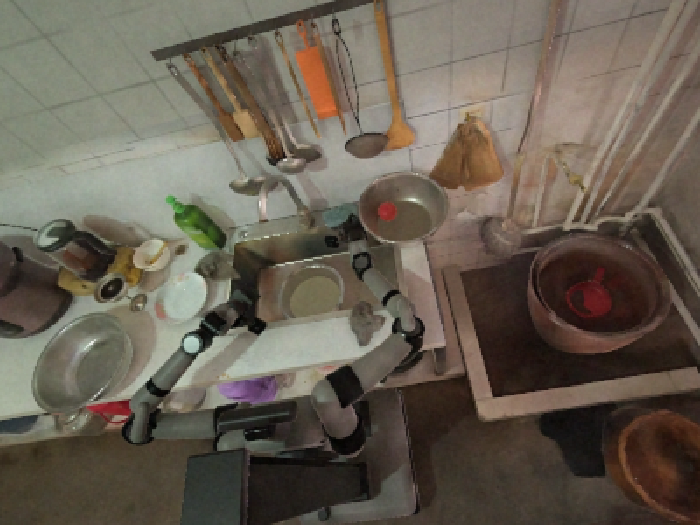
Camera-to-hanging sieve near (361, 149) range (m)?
Seen from the camera, the hanging sieve near (361, 149) lies at a depth of 1.12 m.
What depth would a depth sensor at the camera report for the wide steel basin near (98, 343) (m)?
The wide steel basin near (98, 343) has a depth from the camera of 1.38 m.
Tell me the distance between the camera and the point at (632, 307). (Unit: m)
In camera coordinates, the point at (632, 307) has a depth of 1.49 m.
